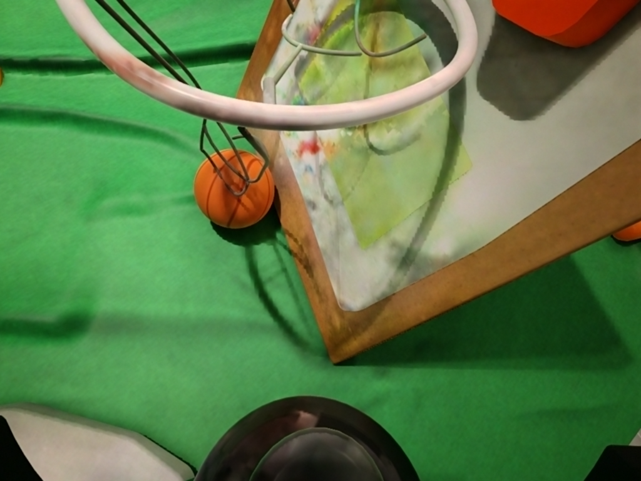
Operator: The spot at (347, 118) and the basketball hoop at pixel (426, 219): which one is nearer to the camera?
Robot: the spot at (347, 118)
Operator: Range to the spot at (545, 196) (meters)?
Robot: around 0.147 m
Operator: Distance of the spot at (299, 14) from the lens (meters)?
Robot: around 0.257 m
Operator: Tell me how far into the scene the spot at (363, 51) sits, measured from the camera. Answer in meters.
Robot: around 0.165 m
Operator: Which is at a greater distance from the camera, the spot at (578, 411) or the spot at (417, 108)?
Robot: the spot at (578, 411)
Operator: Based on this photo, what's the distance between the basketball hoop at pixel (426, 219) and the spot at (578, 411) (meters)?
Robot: around 0.221 m
